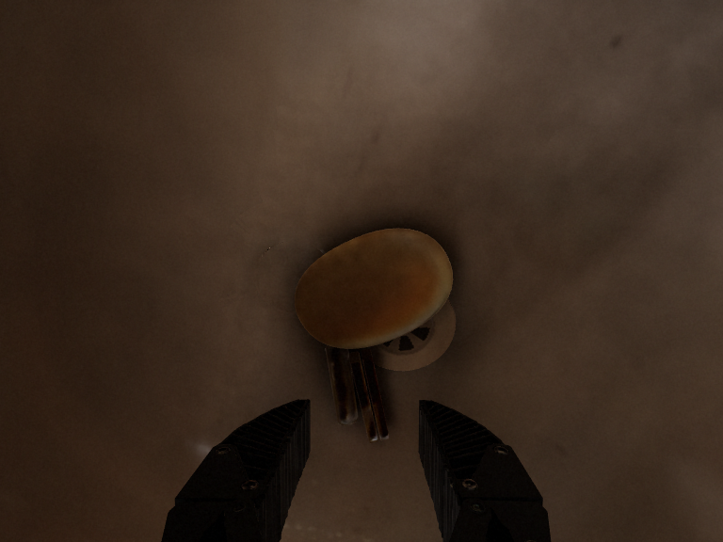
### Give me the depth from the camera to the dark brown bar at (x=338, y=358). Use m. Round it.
0.19 m

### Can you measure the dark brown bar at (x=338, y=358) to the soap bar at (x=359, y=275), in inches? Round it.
2 in

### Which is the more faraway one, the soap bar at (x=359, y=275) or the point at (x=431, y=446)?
the soap bar at (x=359, y=275)

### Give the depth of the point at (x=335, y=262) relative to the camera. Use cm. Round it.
16 cm

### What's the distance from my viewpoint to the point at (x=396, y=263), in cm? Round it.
16 cm

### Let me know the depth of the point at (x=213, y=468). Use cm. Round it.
12 cm

